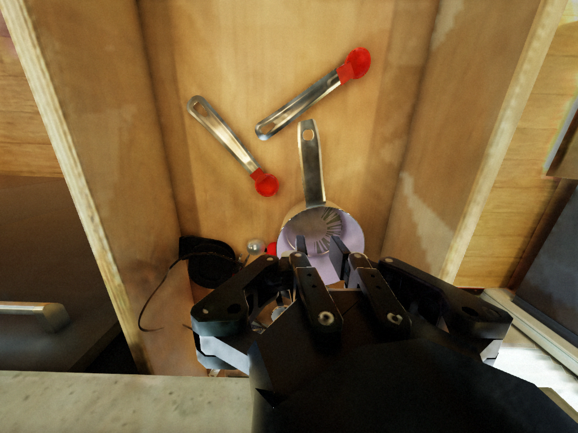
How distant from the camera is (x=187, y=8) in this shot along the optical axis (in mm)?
152

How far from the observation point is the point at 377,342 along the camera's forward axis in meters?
0.066

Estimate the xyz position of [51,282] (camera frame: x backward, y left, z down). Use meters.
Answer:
(-0.235, 0.297, 0.083)

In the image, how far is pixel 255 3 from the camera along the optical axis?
151mm

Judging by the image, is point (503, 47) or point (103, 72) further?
point (103, 72)

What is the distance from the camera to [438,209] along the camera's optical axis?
14.5 centimetres

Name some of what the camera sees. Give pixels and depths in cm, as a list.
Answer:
- red measuring spoon (340,76): 15.8 cm
- small silver measuring spoon (257,247): 21.7 cm

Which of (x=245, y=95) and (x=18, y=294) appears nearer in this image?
(x=245, y=95)

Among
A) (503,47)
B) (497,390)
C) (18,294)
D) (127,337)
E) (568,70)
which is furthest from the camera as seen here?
(568,70)

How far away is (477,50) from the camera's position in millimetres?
118

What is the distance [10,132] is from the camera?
894mm

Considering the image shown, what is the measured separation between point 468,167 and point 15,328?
40.2 centimetres

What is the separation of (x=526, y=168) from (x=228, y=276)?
1.471 m

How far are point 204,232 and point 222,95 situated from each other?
144 millimetres

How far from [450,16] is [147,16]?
0.776 ft

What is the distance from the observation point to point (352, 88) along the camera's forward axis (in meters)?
0.171

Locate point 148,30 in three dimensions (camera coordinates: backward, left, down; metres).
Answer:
(-0.158, 0.118, -0.156)

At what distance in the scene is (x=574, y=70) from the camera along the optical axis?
79.2 cm
